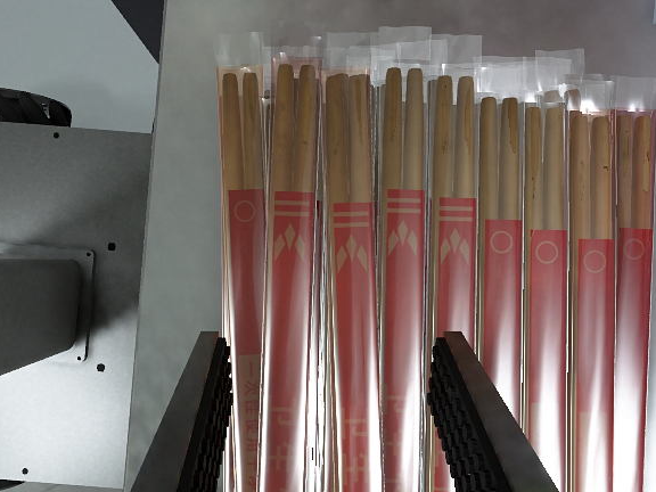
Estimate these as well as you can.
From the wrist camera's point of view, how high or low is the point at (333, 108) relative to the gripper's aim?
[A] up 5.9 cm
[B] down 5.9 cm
A
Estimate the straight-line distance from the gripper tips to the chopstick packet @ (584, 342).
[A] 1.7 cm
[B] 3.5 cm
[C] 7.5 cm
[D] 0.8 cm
C
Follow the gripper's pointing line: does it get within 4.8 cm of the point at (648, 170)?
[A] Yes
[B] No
B
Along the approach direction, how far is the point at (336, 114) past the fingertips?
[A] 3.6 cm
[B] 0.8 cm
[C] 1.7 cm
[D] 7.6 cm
A
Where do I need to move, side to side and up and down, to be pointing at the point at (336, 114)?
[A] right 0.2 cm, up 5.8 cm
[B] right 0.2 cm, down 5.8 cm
A
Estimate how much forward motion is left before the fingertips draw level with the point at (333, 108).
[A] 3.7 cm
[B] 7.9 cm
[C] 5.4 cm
A
